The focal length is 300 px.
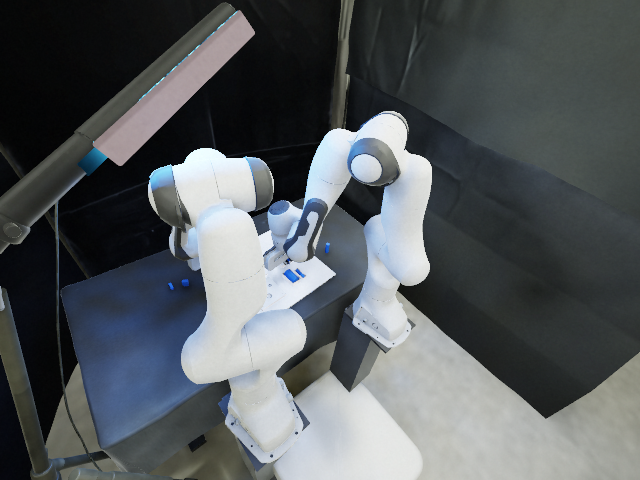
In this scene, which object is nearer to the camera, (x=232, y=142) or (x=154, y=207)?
(x=154, y=207)

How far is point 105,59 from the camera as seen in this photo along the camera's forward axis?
1122mm

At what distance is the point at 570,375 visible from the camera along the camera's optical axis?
56.87 inches

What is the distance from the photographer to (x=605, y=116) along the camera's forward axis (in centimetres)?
106.5

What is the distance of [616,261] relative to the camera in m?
1.236

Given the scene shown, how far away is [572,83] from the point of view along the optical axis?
1098 mm

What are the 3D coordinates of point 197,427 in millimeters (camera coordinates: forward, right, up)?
(992, -405, -619)

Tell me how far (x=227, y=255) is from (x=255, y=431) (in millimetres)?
520

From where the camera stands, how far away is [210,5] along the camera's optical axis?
1262 mm

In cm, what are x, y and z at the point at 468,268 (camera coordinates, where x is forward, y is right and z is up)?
(171.9, 85.0, -16.3)

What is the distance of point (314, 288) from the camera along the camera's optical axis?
1.175m

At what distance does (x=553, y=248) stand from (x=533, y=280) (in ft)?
0.676

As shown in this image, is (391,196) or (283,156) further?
(283,156)

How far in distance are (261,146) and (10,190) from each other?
4.951 ft

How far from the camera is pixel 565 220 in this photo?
1.313m

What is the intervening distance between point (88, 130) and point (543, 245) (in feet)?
5.637

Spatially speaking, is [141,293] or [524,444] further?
[524,444]

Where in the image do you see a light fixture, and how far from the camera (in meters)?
(34,196), 0.400 meters
